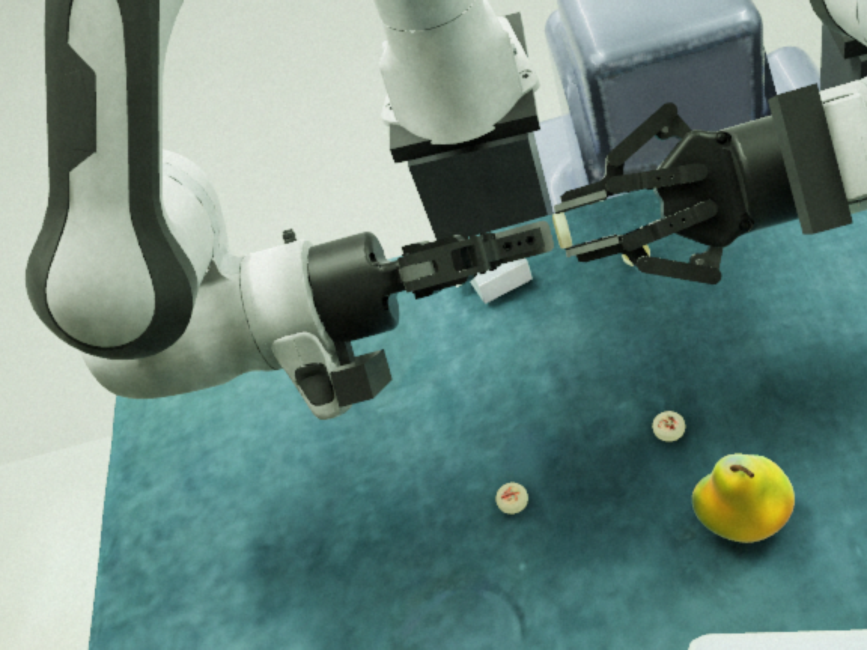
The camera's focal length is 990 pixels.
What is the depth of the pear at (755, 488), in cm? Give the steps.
Physical size ≈ 6.8 cm
Endpoints: (713, 531), (778, 466)
Size in pixels = √((778 − 713)² + (531 − 466)²) = 92 px
Distance from the camera = focal length × physical size ÷ size in pixels = 990 × 6.8 ÷ 92 = 73.2 cm
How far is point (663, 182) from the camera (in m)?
0.69
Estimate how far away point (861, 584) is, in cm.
71.4
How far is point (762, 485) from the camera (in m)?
0.71
